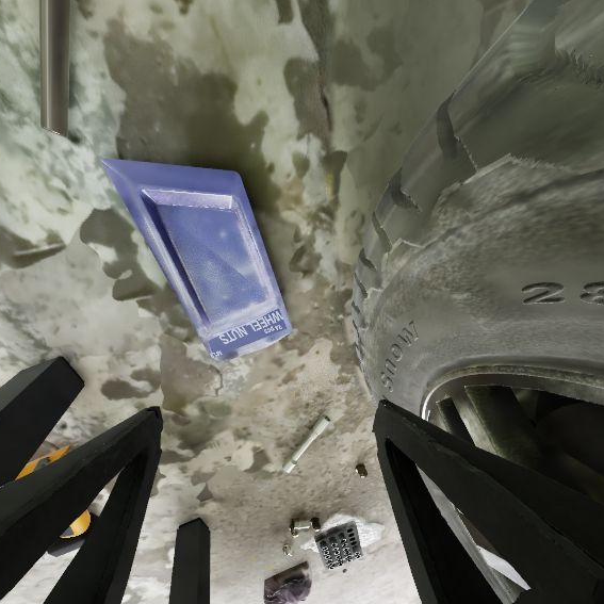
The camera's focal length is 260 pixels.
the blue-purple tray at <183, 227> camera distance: 13 inches
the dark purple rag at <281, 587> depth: 25 inches
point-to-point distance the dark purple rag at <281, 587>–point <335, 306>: 35 inches
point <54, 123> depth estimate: 10 inches
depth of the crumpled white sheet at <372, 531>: 27 inches
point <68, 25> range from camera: 10 inches
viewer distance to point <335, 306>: 18 inches
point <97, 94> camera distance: 11 inches
